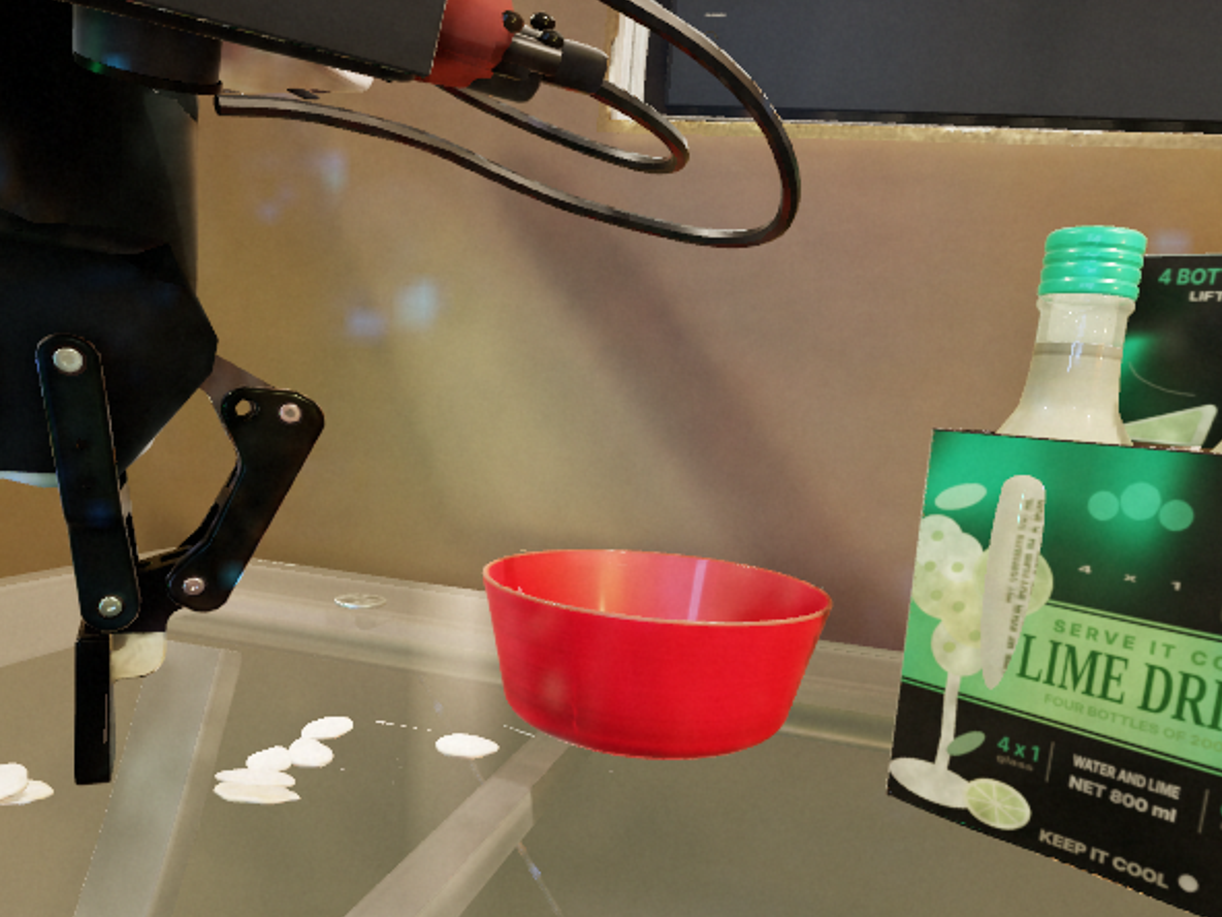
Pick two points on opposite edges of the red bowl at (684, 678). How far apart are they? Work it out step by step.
Real span ≈ 10.0 cm
Edges: (495, 640), (804, 670)
Span in the image = √((804 - 495)² + (670 - 640)²) = 310 px
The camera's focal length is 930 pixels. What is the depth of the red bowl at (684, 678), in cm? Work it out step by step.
Distance = focal length · real span / span in the image = 930 · 10.0 / 310 = 30.0 cm
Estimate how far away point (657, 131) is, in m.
0.202
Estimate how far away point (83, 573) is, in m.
0.216
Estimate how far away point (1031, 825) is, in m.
0.253
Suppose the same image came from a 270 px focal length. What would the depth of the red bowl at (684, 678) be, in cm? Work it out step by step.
Distance = focal length · real span / span in the image = 270 · 10.0 / 310 = 8.7 cm
